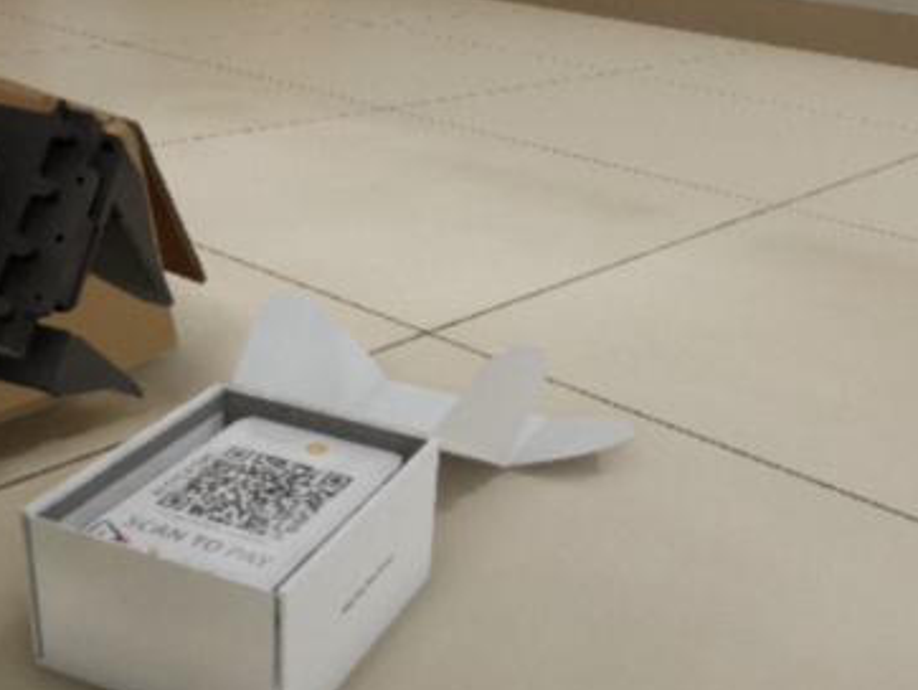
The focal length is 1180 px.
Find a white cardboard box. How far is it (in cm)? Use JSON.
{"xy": [229, 627], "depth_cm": 47.4}
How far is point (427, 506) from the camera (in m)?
0.587
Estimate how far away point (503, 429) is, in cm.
68.7
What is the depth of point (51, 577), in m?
0.504
